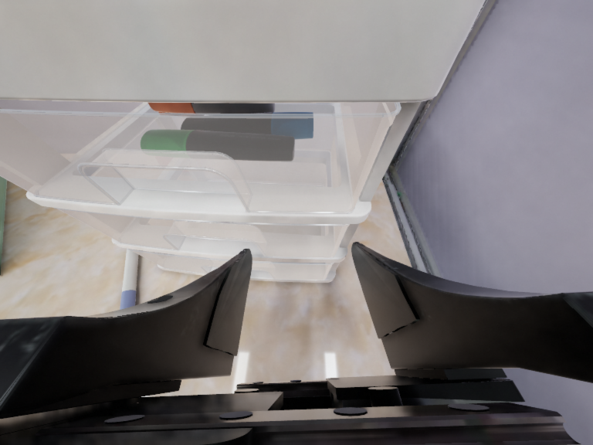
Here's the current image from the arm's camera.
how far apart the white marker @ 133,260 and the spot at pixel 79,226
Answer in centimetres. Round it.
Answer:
14
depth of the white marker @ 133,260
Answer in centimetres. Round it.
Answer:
23
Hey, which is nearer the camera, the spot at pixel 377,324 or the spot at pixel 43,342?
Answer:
spot at pixel 43,342
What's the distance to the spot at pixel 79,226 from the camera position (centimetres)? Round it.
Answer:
27
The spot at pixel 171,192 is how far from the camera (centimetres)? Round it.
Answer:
12
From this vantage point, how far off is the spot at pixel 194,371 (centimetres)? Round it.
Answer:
7
